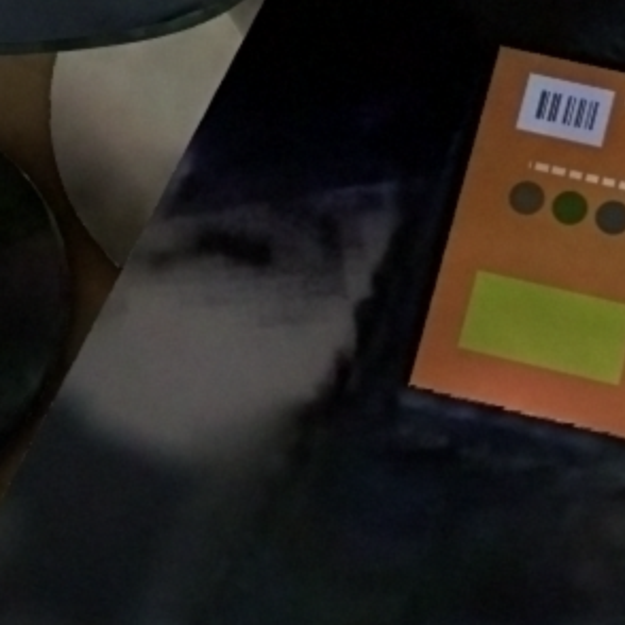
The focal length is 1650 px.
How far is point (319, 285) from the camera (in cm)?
85.5
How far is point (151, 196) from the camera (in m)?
1.275
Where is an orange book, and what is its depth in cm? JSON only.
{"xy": [613, 203], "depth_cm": 85.0}
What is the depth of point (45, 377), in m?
1.262
